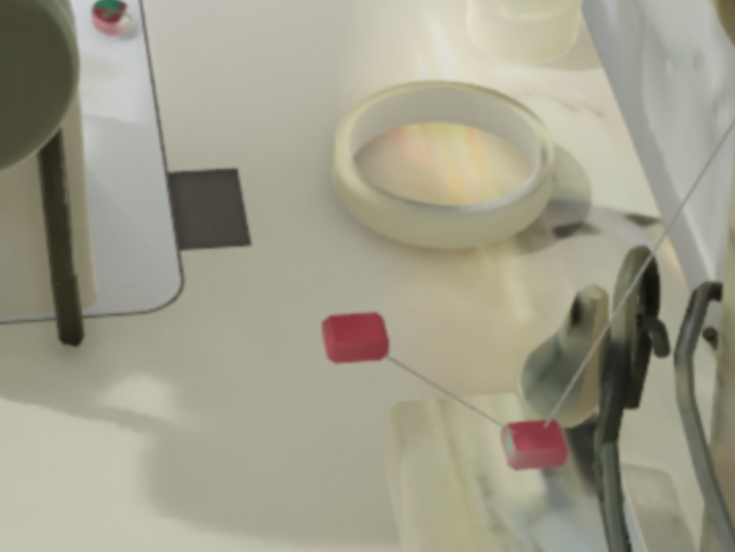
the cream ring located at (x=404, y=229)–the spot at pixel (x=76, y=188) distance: 14.6 cm
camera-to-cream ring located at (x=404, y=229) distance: 107.0 cm
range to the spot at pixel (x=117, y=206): 108.6 cm
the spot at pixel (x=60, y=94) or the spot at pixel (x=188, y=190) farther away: the spot at pixel (x=188, y=190)
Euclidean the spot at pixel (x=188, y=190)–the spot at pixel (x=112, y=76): 8.8 cm
